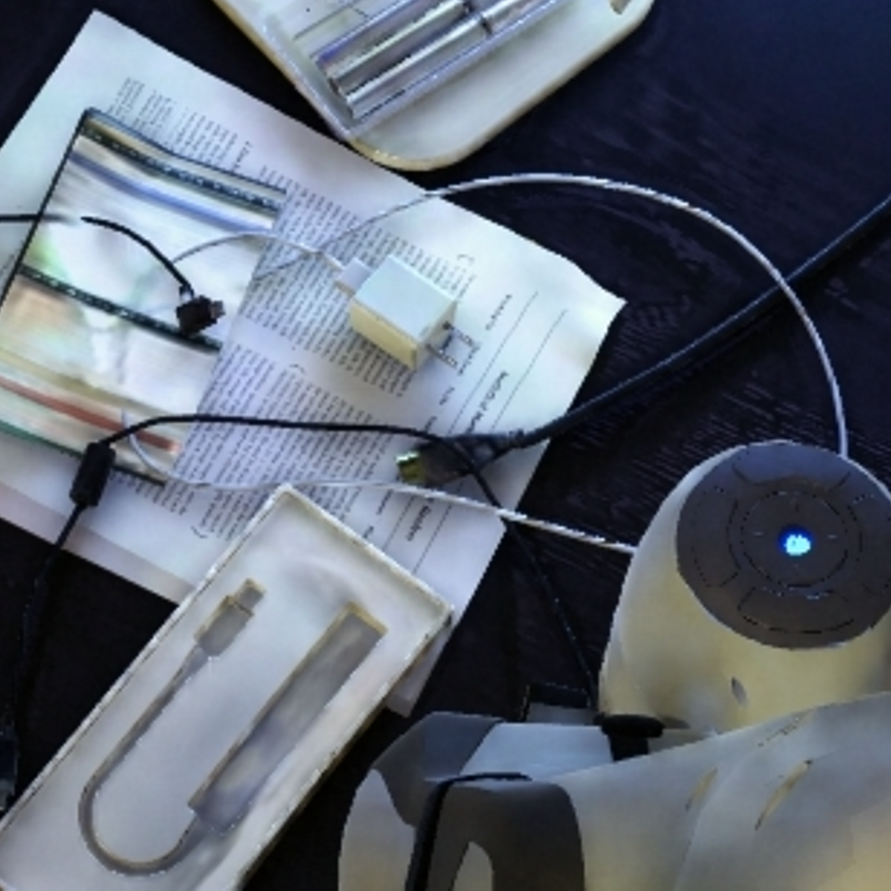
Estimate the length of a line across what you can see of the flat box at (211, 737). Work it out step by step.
Real size ≈ 9.3 cm
Edge pixels: (129, 668), (300, 811)
Size in the image = √((300 - 129)² + (811 - 668)²) = 223 px
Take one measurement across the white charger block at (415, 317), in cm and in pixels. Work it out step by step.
Real size ≈ 3.7 cm
Edge pixels: (390, 353), (438, 286)
Size in the image = √((438 - 390)² + (353 - 286)²) = 82 px
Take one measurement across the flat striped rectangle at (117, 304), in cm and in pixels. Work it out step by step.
Real size ≈ 14.9 cm
Edge pixels: (55, 451), (181, 153)
Size in the image = √((181 - 55)² + (451 - 153)²) = 324 px
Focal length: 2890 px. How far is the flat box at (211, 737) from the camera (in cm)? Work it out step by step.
Depth = focal length × real size / size in the image = 2890 × 9.3 / 223 = 120.5 cm
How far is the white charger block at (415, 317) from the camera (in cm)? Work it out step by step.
Depth = focal length × real size / size in the image = 2890 × 3.7 / 82 = 130.4 cm
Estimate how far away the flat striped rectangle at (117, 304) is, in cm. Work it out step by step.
Depth = focal length × real size / size in the image = 2890 × 14.9 / 324 = 132.9 cm
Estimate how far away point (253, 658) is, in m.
1.205
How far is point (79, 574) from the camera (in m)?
1.233
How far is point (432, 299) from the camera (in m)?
1.256
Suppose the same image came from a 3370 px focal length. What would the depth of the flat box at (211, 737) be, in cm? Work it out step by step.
Depth = focal length × real size / size in the image = 3370 × 9.3 / 223 = 140.5 cm
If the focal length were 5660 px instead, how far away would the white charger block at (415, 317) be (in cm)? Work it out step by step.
Depth = focal length × real size / size in the image = 5660 × 3.7 / 82 = 255.4 cm
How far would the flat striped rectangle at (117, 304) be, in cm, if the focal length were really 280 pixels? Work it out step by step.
Depth = focal length × real size / size in the image = 280 × 14.9 / 324 = 12.9 cm
